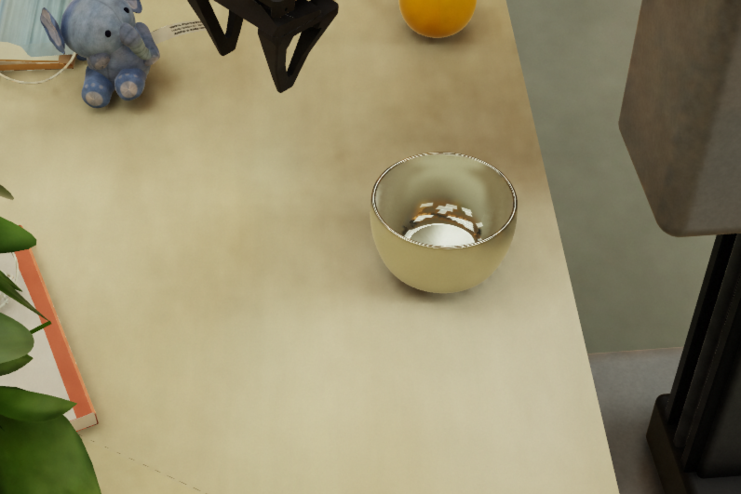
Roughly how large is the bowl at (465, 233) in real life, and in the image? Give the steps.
True span: about 10.8 cm
Edges: (370, 222), (516, 222)
Span in pixels = 516 - 370 = 146 px
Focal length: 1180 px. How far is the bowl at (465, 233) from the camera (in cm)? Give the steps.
Depth = focal length * true span / span in pixels = 1180 * 10.8 / 146 = 87.3 cm
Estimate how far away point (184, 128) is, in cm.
106.3
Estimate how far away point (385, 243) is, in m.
0.880
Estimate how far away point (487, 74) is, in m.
1.114
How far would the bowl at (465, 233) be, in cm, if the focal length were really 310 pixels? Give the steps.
Depth = focal length * true span / span in pixels = 310 * 10.8 / 146 = 22.9 cm
